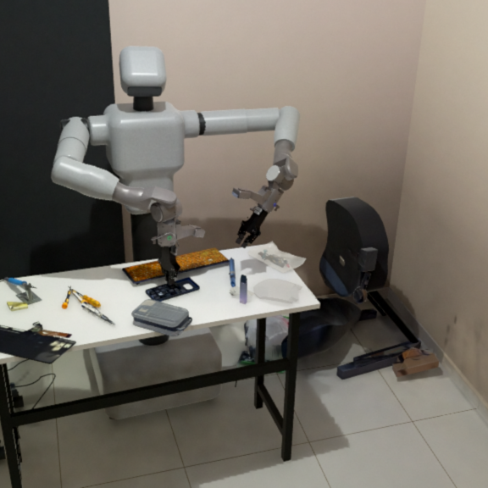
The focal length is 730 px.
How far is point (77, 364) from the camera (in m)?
3.244
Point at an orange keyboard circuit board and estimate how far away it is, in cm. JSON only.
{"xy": [214, 255], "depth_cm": 265.7}
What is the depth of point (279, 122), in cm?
267.1
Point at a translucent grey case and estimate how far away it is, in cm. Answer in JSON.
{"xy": [170, 324], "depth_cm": 220.6}
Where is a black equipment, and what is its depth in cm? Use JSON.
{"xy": [343, 268], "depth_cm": 318.1}
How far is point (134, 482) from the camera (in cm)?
265.8
